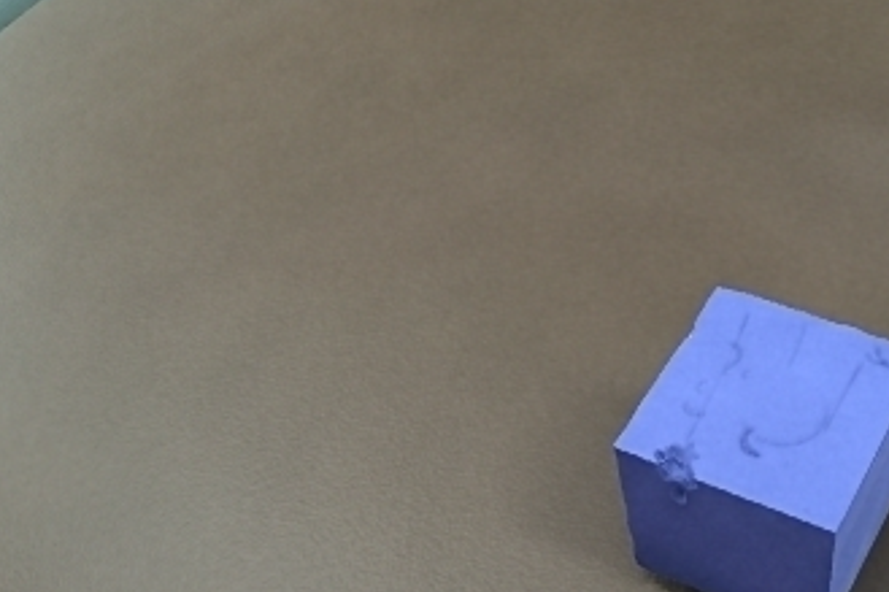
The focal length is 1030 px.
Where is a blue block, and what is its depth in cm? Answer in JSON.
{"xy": [760, 455], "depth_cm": 23.6}
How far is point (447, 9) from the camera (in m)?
0.512
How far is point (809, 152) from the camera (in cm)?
38.9
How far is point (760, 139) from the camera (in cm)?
39.9
